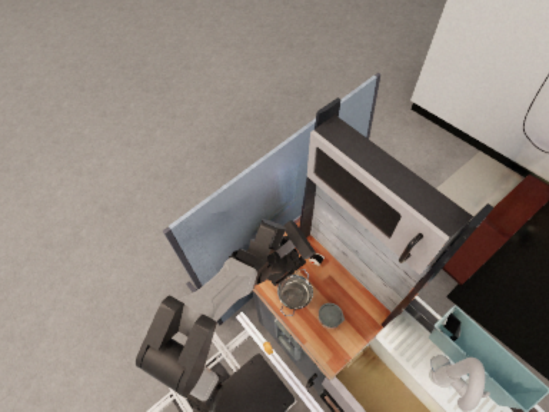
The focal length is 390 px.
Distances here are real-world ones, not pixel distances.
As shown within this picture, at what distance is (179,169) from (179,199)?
0.624 ft

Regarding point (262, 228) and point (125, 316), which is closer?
point (262, 228)

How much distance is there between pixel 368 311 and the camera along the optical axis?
3.522ft

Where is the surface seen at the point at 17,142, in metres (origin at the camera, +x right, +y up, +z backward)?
(-1.489, 0.370, -2.143)

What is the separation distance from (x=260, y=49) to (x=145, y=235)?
4.762ft

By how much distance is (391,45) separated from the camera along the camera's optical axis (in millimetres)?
2477

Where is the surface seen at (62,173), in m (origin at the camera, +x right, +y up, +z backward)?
(-1.149, 0.174, -2.013)

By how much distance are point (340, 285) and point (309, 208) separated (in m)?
0.248

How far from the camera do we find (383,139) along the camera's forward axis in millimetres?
2074

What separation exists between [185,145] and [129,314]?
94.1cm

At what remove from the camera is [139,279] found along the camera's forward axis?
5.537 ft

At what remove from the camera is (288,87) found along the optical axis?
2.305 meters

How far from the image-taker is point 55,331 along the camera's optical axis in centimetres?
157.3

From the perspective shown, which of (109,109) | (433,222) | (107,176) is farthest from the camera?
(109,109)

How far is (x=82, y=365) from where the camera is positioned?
150.0cm

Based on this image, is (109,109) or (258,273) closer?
(258,273)

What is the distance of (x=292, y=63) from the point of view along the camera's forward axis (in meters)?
2.418
